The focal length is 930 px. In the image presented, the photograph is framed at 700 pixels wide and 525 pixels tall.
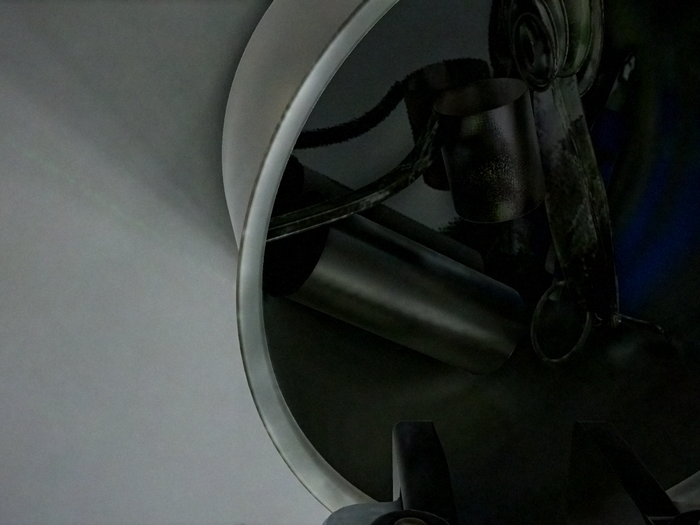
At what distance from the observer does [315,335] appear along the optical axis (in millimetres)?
305

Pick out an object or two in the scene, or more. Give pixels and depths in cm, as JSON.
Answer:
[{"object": "small metallic container", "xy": [498, 179], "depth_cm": 28.2}, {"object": "utensil", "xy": [572, 169], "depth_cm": 28.9}, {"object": "dark metallic cylinder", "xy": [383, 274], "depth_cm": 28.1}]

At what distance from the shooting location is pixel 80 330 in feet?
0.99

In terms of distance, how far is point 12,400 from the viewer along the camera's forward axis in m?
0.31

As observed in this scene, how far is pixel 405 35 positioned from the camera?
288 millimetres

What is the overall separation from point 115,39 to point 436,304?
0.12 m

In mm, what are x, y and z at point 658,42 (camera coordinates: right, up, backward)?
(101, 72, -303)

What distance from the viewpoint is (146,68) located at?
0.902ft

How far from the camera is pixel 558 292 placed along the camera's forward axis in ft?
1.09

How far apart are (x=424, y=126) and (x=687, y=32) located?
0.284 feet

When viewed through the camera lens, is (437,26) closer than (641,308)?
Yes

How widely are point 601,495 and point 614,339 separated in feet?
0.57

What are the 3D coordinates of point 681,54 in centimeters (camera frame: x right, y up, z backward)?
(10.6, 6.7, -29.7)

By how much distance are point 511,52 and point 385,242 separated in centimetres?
7.6

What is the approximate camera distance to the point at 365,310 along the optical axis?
0.28 m

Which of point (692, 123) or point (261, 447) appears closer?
point (692, 123)

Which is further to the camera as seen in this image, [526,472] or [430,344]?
[430,344]

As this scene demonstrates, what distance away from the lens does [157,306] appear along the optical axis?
0.31 m
